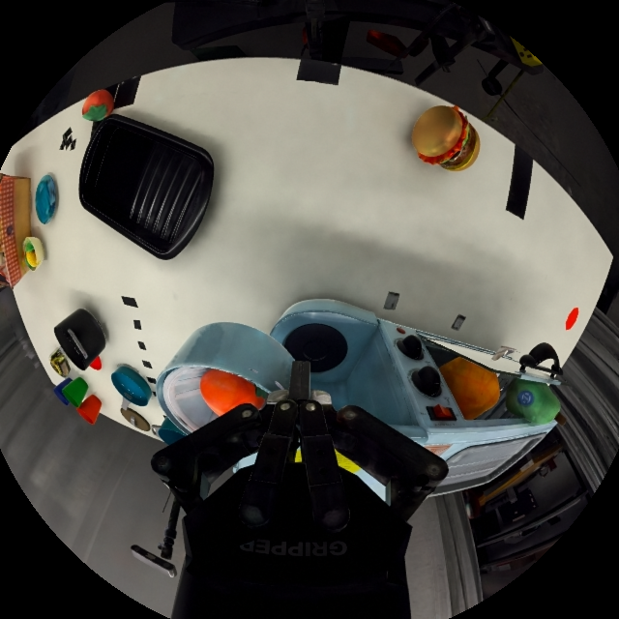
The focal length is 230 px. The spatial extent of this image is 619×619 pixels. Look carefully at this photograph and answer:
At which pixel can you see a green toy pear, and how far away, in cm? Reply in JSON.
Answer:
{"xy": [522, 404], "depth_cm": 17.9}

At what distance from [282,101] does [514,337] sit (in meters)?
0.561

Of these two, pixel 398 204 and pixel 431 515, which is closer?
pixel 398 204

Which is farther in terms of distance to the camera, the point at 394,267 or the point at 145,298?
the point at 145,298

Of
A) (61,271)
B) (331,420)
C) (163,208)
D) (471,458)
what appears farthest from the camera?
(61,271)

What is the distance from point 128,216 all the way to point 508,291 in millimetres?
626

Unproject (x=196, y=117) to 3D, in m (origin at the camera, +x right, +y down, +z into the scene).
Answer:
(-0.142, -0.242, 0.200)

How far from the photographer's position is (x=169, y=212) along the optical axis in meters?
0.256

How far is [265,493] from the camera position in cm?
6.1

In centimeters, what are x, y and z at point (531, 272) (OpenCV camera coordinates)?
(39.7, -6.7, 28.1)

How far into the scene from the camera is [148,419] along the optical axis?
51.0cm

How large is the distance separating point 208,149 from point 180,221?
102 mm

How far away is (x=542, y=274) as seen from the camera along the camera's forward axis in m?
0.280

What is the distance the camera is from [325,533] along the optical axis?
0.052m

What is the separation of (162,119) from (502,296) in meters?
0.588

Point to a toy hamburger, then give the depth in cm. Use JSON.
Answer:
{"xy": [437, 140], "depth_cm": 16.4}

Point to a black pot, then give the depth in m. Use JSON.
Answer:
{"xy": [76, 334], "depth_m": 0.279}

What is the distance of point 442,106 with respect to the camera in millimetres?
148

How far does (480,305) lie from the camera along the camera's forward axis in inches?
12.43

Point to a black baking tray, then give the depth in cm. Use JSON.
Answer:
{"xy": [174, 190], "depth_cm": 24.4}

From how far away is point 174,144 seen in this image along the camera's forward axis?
0.630 feet
